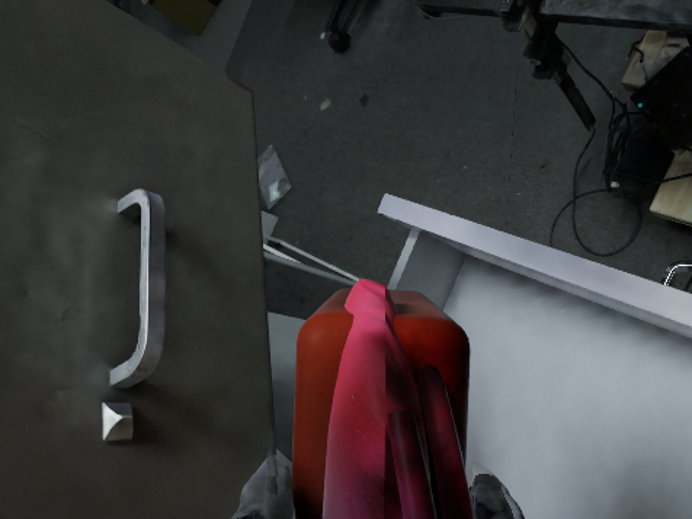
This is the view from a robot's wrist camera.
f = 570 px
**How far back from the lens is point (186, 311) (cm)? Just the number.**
30.5

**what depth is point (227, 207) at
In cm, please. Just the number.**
35.6

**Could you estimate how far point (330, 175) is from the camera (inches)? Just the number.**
74.3

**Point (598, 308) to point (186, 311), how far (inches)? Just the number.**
13.7

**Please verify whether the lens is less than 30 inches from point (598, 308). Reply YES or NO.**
YES

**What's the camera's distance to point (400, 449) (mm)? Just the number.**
115

